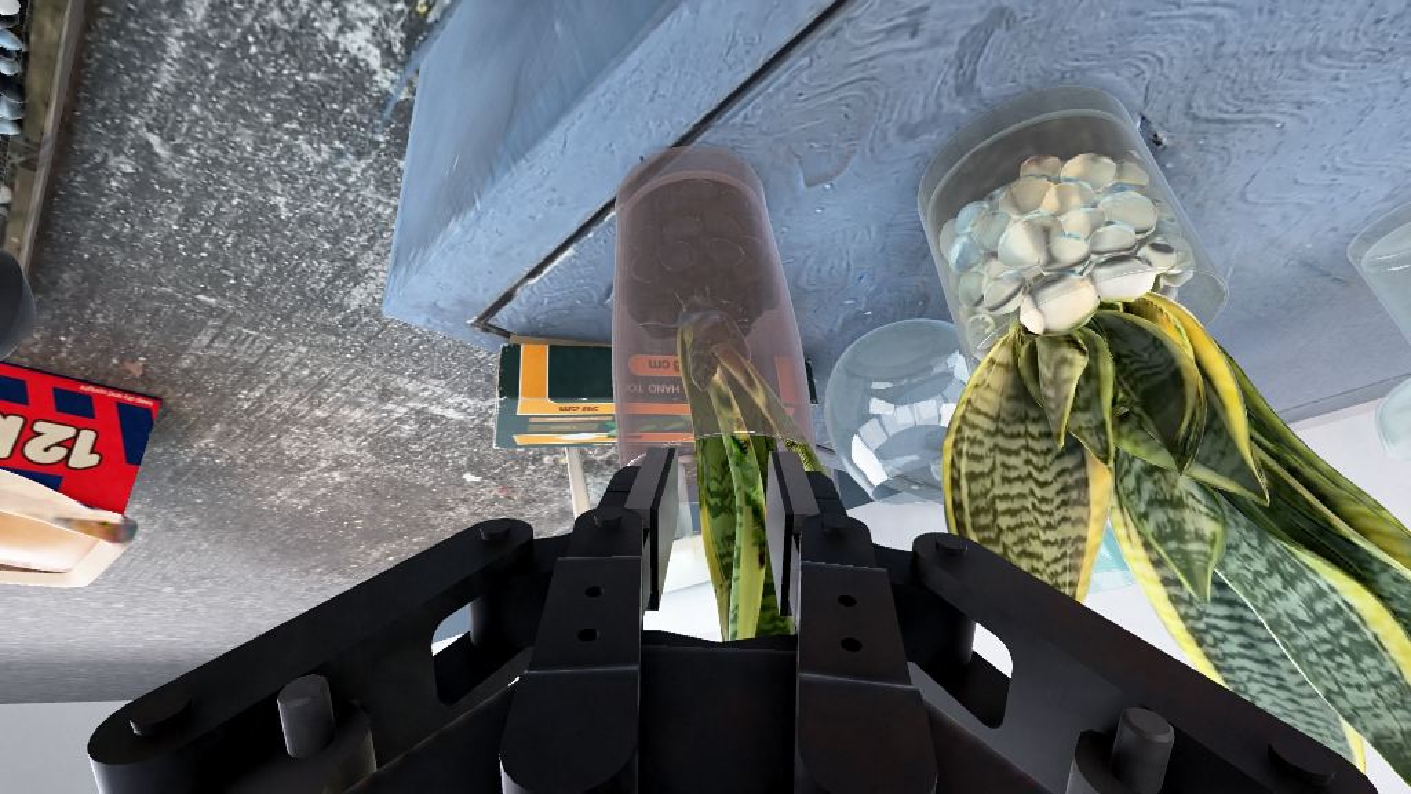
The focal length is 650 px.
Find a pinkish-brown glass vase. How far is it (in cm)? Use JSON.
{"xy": [689, 371], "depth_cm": 31.3}
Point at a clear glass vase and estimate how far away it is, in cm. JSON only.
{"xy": [1017, 214], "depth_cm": 35.3}
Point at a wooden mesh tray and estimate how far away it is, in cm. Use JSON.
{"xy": [54, 24], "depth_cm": 52.5}
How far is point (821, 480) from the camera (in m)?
0.147
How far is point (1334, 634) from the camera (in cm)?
32.2
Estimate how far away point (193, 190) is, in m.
0.754
